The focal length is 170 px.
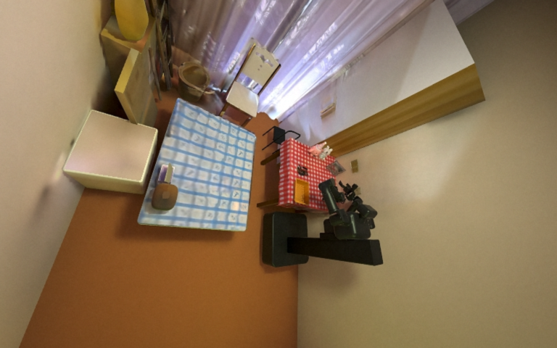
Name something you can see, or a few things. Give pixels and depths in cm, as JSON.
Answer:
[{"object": "orange plastic tray", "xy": [304, 185], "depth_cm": 190.2}, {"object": "black seat", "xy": [277, 135], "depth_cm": 243.4}, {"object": "white chair", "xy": [261, 70], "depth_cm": 199.2}, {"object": "bucket", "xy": [190, 92], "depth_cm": 198.3}]

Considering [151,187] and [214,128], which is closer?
[151,187]

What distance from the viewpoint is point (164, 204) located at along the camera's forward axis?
116.7 cm

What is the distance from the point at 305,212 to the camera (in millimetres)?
2504

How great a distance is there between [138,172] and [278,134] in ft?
5.468

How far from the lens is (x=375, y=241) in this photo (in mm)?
1349

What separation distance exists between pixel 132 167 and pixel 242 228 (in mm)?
985

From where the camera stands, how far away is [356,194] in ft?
6.639

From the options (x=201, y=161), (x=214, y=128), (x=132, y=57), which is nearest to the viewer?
(x=132, y=57)

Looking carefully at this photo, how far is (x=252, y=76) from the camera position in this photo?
205.5cm

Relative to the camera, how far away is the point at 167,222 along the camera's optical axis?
1.283 metres

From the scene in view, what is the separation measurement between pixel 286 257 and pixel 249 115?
177.3 centimetres

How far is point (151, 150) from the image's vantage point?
133.0 cm

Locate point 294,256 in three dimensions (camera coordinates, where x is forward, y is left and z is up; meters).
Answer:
(2.080, -0.199, -1.002)

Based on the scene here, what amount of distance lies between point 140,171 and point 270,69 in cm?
167.3

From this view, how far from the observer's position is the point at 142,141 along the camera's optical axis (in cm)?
131.0

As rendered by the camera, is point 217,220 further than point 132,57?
Yes

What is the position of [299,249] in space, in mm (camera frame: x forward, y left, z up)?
(1884, -228, -836)
